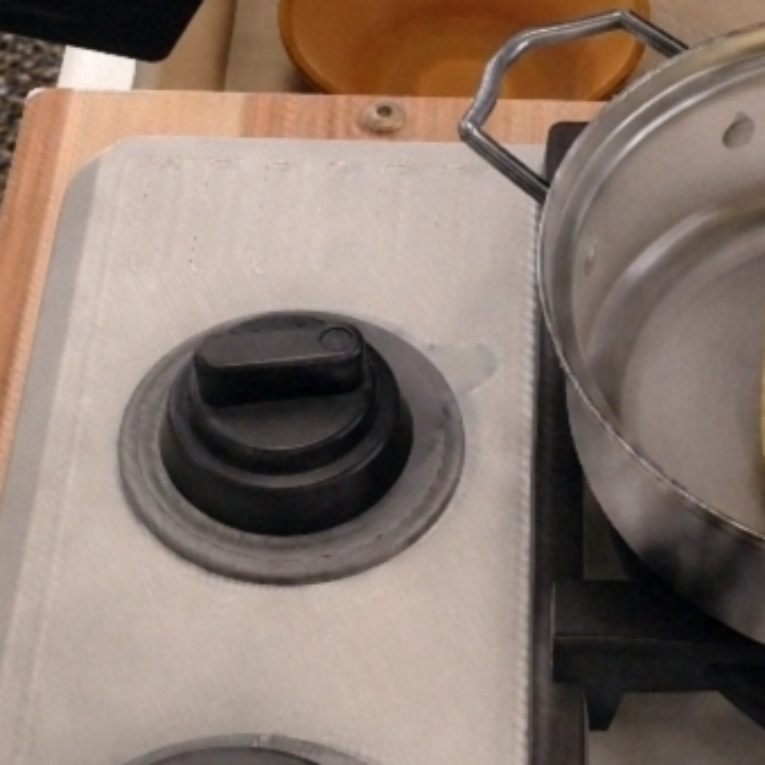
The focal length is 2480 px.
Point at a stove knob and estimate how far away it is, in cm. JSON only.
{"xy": [310, 423], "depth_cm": 34.0}
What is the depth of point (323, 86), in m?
0.520
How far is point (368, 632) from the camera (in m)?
0.334
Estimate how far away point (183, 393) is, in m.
0.349
